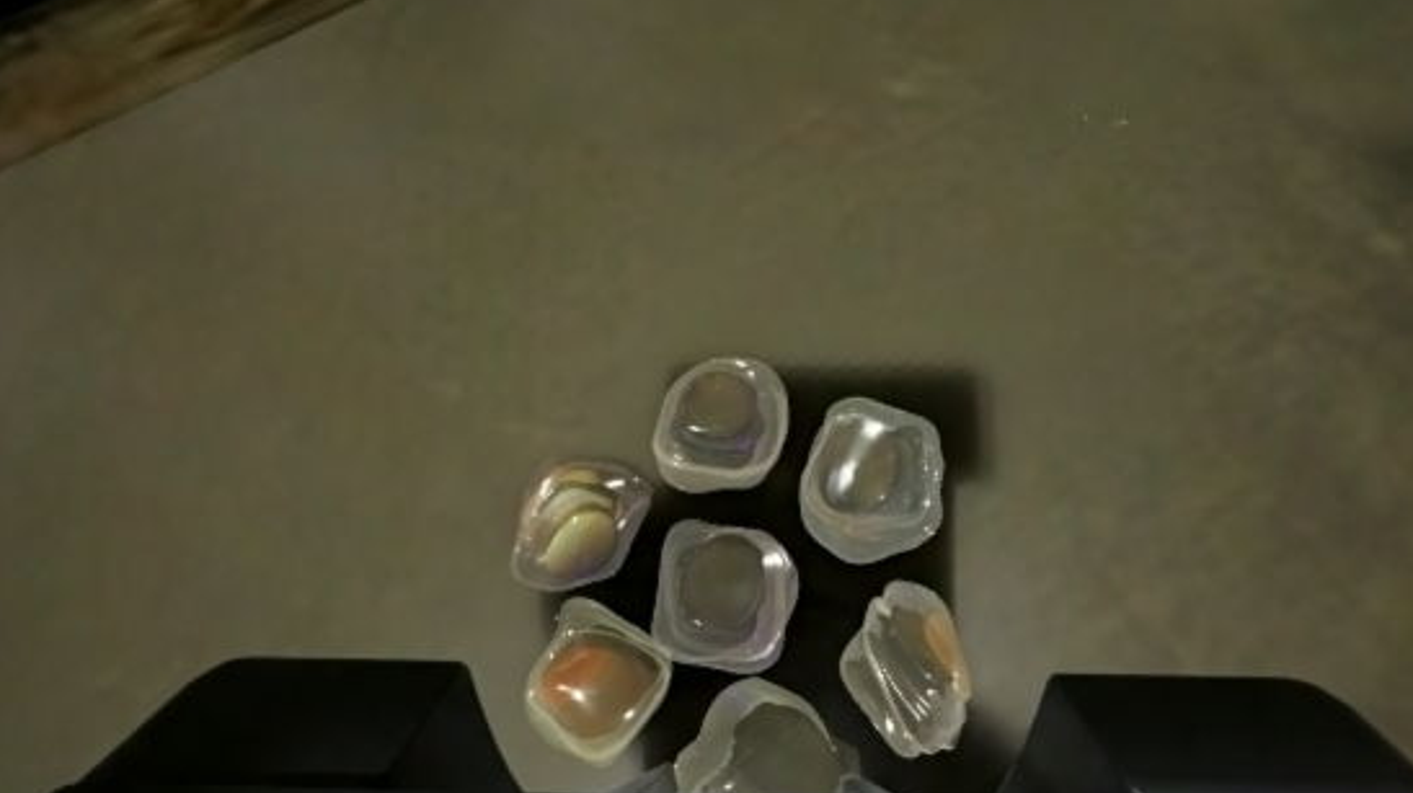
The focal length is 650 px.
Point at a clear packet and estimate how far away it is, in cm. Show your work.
Location: (703, 574)
Edge pixels: (713, 668), (737, 527)
Span in the image = sqrt((737 - 713)**2 + (668 - 527)**2) = 143 px
True span ~ 4.1 cm
Distance from the camera = focal length * true span / span in the image = 650 * 4.1 / 143 = 18.6 cm
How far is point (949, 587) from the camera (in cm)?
20.0
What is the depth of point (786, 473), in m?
0.216
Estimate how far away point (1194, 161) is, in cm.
23.2
